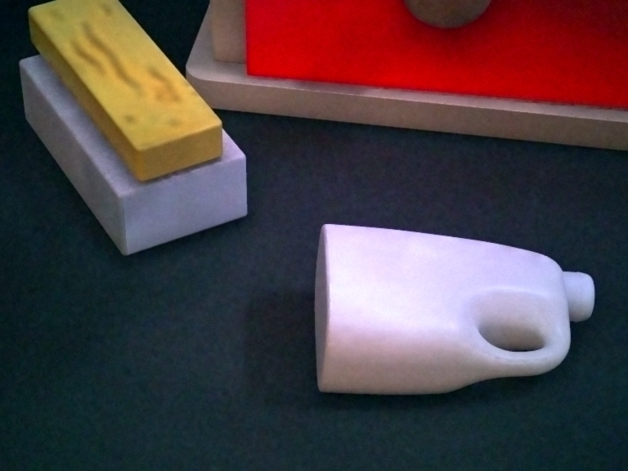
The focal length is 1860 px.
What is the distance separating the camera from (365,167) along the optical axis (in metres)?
0.520

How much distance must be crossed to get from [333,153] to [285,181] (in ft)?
0.061

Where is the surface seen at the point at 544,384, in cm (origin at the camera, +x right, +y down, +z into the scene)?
(5.6, 3.6, 45.3)

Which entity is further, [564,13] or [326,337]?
[564,13]

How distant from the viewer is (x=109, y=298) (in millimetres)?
477

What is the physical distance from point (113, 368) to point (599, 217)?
140 mm

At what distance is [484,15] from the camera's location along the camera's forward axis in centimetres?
50.9

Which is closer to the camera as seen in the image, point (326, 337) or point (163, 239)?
point (326, 337)

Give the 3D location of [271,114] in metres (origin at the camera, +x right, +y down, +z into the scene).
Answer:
(-0.012, -0.035, 0.539)

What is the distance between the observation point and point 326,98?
20.91 inches

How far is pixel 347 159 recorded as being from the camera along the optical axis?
52.3 cm

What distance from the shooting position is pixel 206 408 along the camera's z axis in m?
0.447

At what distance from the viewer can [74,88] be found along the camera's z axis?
50.2cm

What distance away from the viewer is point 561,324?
0.448 meters

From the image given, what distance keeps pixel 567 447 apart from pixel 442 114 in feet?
0.413

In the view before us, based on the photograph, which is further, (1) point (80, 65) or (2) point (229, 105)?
(2) point (229, 105)

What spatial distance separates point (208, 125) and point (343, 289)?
6.8 centimetres

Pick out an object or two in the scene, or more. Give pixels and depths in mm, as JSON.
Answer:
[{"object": "yellow block", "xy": [91, 69], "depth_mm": 498}, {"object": "white toy detergent jug", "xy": [477, 311], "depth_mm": 442}]
